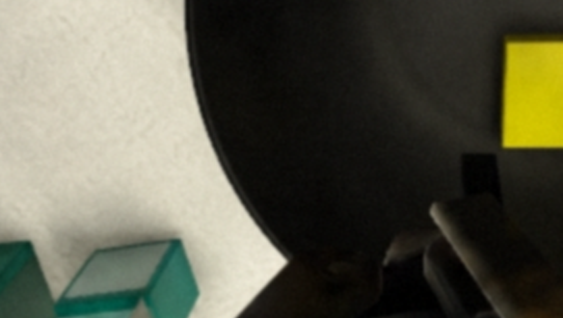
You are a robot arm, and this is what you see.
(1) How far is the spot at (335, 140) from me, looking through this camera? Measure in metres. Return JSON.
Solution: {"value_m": 0.234}
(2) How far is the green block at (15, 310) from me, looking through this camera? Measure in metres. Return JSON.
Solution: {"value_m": 0.277}
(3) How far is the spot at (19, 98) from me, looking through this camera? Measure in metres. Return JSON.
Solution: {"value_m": 0.271}
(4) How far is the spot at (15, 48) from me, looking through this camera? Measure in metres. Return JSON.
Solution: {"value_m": 0.264}
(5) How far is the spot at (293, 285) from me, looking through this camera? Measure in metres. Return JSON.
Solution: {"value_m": 0.116}
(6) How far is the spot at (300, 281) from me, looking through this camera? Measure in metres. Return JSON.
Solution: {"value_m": 0.117}
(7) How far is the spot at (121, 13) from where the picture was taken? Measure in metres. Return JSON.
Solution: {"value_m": 0.252}
